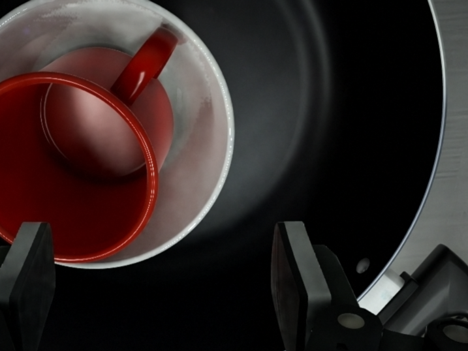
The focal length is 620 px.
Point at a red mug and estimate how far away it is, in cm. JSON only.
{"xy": [23, 155], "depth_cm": 33.1}
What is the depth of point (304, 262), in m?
0.139
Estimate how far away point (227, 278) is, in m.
0.374
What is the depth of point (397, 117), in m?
0.307
